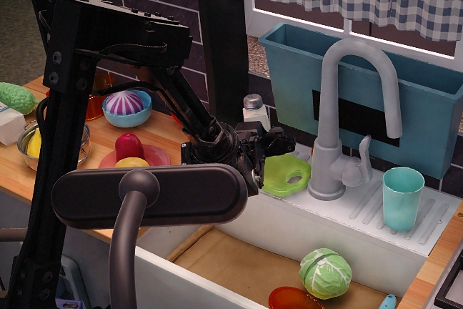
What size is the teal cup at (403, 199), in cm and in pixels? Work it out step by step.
Real size ≈ 7.7 cm
Opposite edges: (403, 166), (403, 231)
Size in pixels = 231 - 166 = 65 px
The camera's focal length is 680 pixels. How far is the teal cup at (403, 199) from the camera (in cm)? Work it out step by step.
Distance = focal length × real size / size in pixels = 680 × 7.7 / 65 = 80.6 cm
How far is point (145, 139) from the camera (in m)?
0.982
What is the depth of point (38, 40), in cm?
239.6
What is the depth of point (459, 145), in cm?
81.4
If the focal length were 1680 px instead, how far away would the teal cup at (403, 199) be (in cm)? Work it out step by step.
Distance = focal length × real size / size in pixels = 1680 × 7.7 / 65 = 199.0 cm
